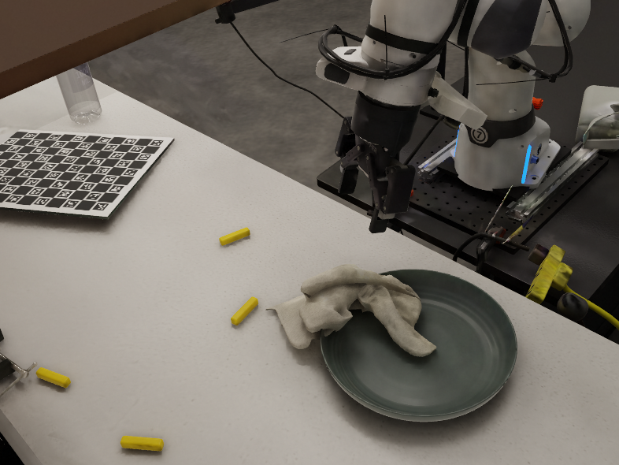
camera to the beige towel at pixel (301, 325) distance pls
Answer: It's roughly 910 mm from the lens.
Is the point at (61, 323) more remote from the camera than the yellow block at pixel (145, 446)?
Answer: yes
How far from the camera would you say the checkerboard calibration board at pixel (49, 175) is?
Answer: Its depth is about 1268 mm.
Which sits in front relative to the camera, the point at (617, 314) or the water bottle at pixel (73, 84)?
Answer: Pretty sure it's the water bottle at pixel (73, 84).
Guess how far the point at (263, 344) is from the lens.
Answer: That's 926 mm.
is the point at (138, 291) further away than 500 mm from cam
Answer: yes
